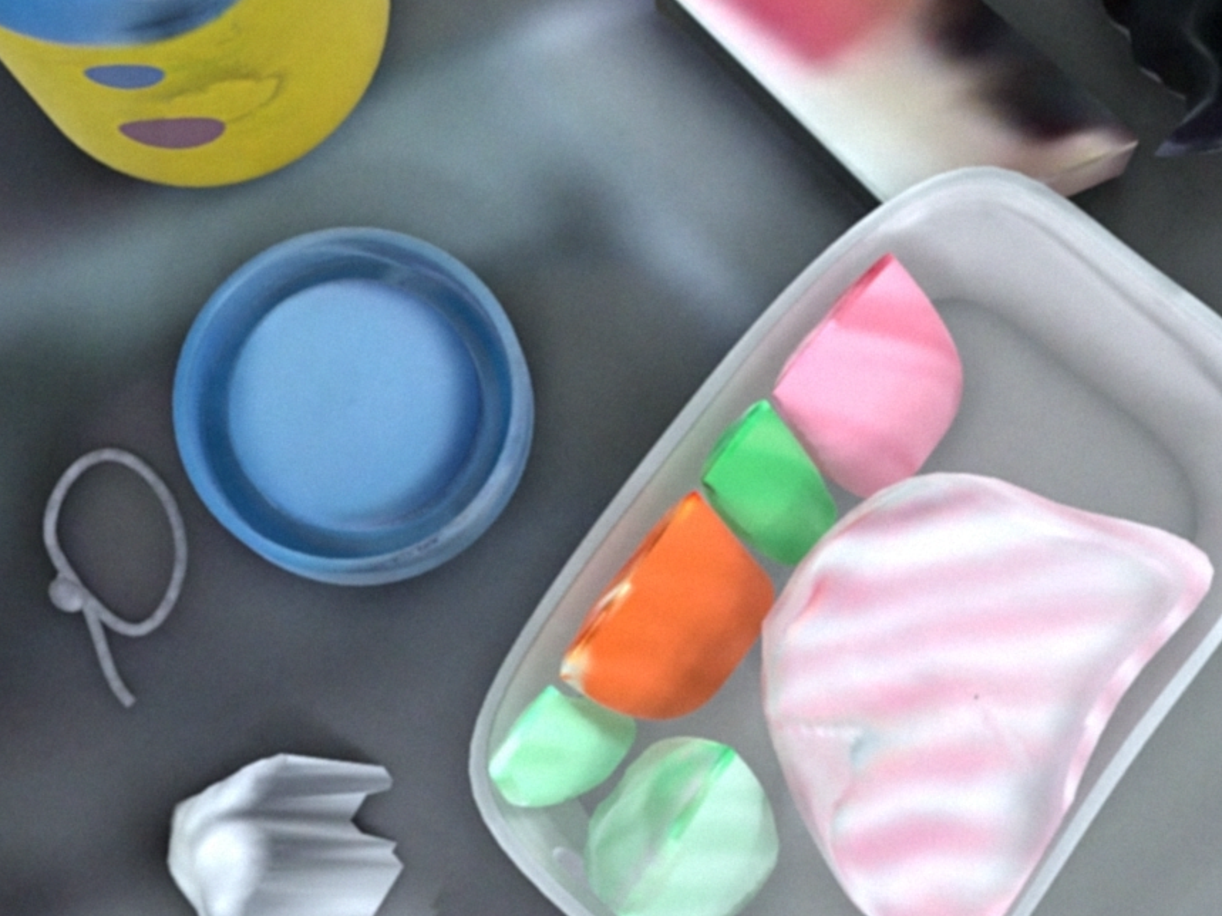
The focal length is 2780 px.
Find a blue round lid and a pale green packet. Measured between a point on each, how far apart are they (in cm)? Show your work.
Blue round lid: at (303, 361), depth ~ 72.8 cm
Pale green packet: at (684, 839), depth ~ 64.3 cm
Gap across the image ~ 15.2 cm
Depth gap = 72.8 - 64.3 = 8.5 cm
Total distance = sqrt(gap across the image**2 + depth gap**2) = sqrt(15.2**2 + 8.5**2) = 17.4 cm
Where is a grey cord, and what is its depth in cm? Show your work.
Pixel: (73, 595)
Edge pixels: (57, 578), (183, 578)
Size in the image = 183 - 57 = 126 px
Actual size ~ 3.4 cm
Distance = focal length * actual size / size in the image = 2780 * 3.4 / 126 = 75.0 cm
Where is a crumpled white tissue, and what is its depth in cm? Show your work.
Pixel: (292, 829)
Edge pixels: (169, 849), (392, 849)
Size in the image = 392 - 169 = 223 px
Actual size ~ 5.8 cm
Distance = focal length * actual size / size in the image = 2780 * 5.8 / 223 = 72.3 cm
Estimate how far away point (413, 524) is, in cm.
73.4
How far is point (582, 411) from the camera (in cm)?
75.2
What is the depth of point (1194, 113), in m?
0.727
